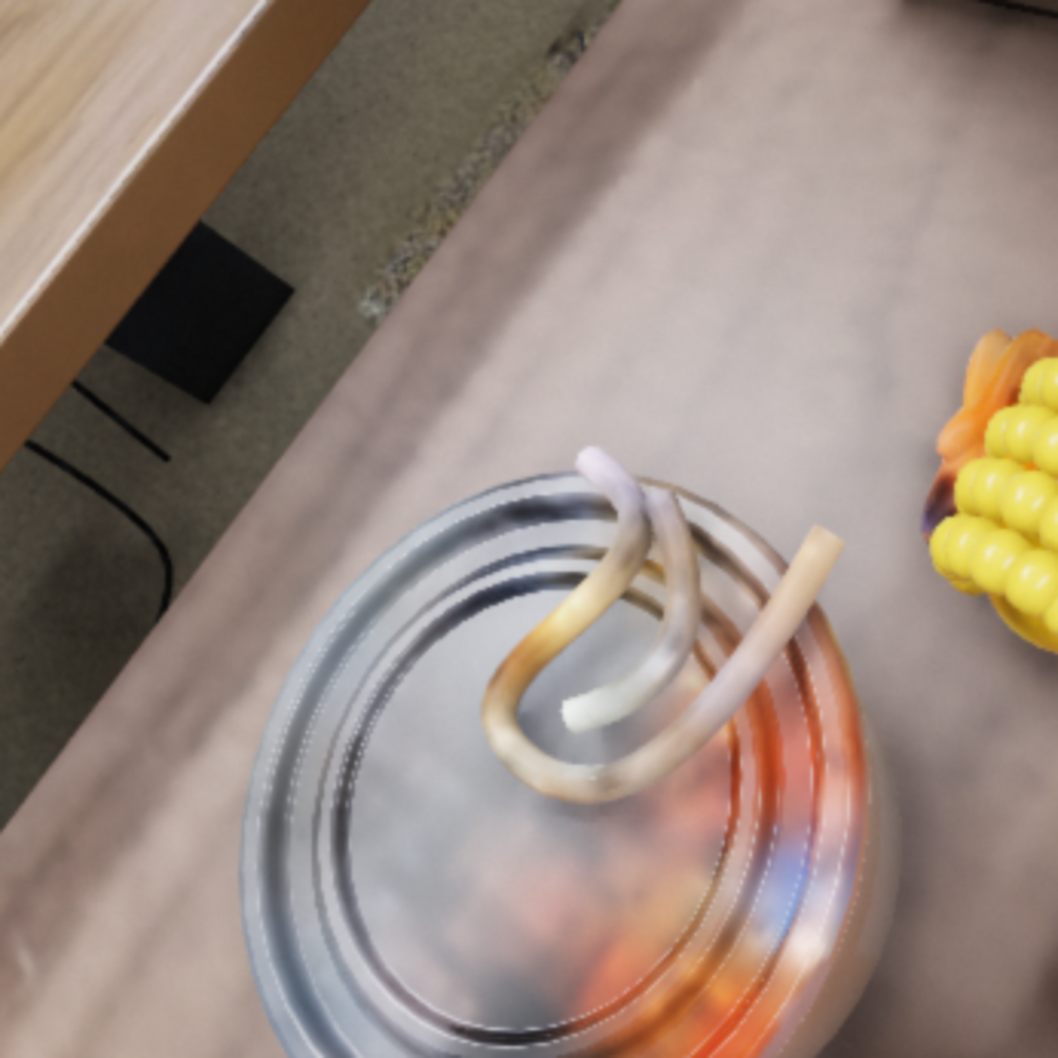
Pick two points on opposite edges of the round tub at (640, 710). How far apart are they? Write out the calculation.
Actual size ≈ 13.2 cm
Opposite edges: (251, 772), (892, 772)
Size in the image = 892 - 251 = 641 px
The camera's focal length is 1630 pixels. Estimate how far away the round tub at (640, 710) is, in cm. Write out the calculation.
Depth = focal length × actual size / size in the image = 1630 × 13.2 / 641 = 33.6 cm
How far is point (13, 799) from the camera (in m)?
1.47
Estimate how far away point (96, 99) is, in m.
0.41
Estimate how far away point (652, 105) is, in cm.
45.4
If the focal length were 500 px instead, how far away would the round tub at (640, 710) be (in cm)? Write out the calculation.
Depth = focal length × actual size / size in the image = 500 × 13.2 / 641 = 10.3 cm
